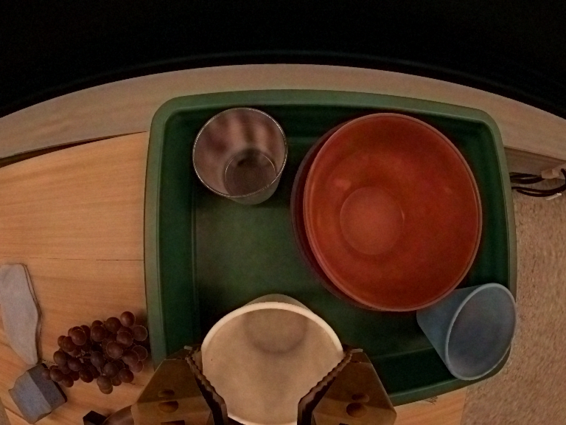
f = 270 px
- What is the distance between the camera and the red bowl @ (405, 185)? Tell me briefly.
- 236 mm from the camera.
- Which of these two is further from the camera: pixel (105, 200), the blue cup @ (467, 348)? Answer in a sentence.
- Pixel (105, 200) is more distant.
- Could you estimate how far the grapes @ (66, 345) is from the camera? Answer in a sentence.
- It's 197 mm away.
